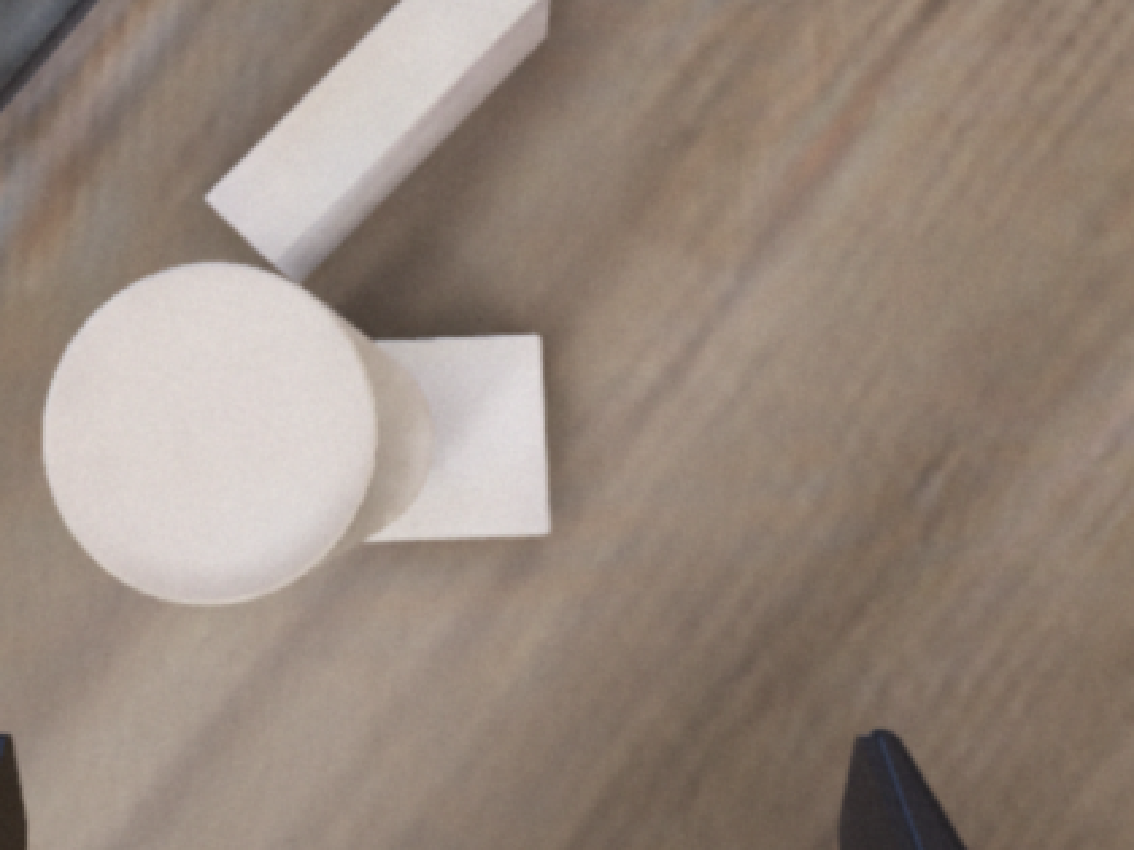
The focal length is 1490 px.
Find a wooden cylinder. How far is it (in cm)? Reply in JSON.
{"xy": [193, 446], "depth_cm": 13.0}
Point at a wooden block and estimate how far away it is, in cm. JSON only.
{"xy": [376, 90], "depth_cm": 22.8}
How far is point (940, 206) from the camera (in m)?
0.250
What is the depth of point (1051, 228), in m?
0.248
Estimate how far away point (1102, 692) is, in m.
0.236
